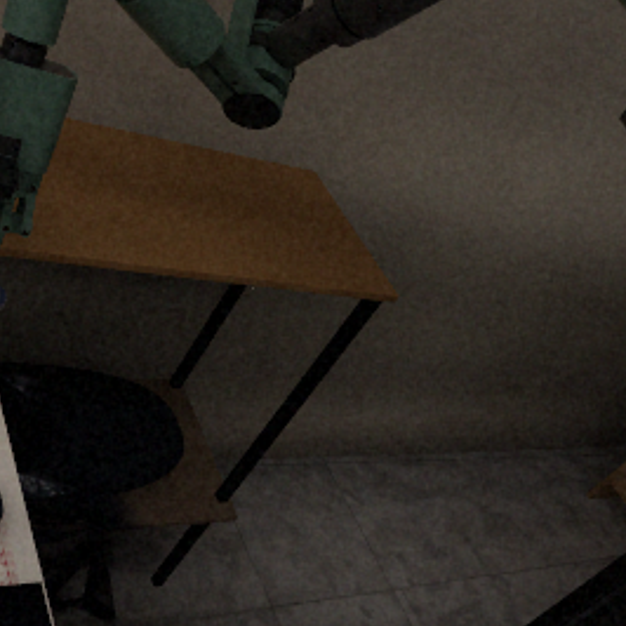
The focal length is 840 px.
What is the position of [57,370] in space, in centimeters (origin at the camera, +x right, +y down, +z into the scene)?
(-43.7, 9.8, 138.6)

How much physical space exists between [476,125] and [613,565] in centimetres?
88.5

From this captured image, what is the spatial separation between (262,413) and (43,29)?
4.344 ft

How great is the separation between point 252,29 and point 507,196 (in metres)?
0.905

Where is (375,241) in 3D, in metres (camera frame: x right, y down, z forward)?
(0.110, -0.134, 1.618)

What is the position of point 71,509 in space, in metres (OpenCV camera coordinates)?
(-0.388, 0.315, 1.301)

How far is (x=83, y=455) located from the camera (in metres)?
1.281

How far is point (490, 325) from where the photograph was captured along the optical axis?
2055mm

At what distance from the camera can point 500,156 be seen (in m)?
1.594

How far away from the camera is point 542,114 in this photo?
5.112 ft

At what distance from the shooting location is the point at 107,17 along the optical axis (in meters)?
1.038

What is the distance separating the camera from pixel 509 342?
85.01 inches

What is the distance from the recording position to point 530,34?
1.398 metres

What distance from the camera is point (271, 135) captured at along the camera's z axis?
130.6 cm

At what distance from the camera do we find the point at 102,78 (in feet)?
3.599
